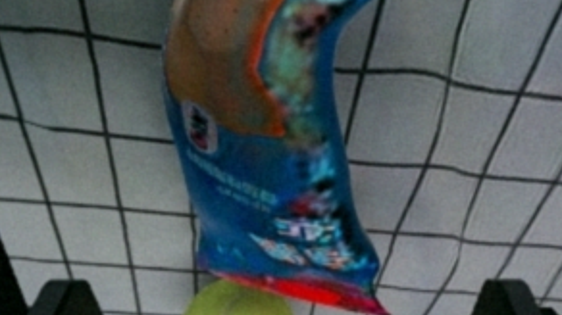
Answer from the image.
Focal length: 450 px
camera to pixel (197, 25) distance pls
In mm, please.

roughly 137 mm

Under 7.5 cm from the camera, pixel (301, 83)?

no

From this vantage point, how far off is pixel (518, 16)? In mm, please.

roughly 177 mm

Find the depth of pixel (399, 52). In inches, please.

roughly 7.4 in

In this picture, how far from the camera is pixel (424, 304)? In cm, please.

roughly 29.2 cm

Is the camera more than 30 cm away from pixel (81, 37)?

no

